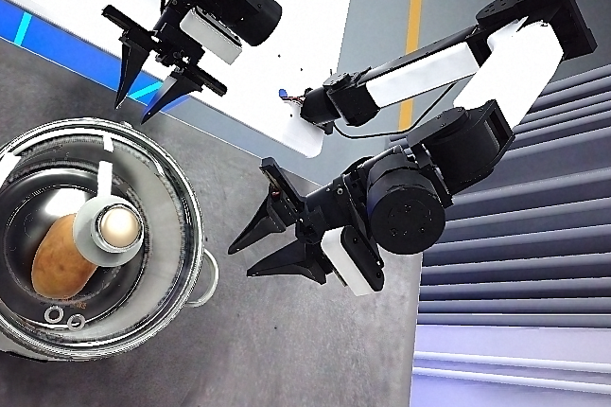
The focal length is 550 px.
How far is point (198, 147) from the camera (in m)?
0.797
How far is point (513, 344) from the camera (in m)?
1.582
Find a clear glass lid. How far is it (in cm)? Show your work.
Pixel: (85, 219)
Edges: (83, 118), (83, 357)
Size in pixels = 357 − 118 = 239 px
Physical size ≈ 23.2 cm
Depth = focal length × physical size ÷ size in pixels = 550 × 23.2 ÷ 239 = 53.4 cm
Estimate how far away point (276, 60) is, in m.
0.915
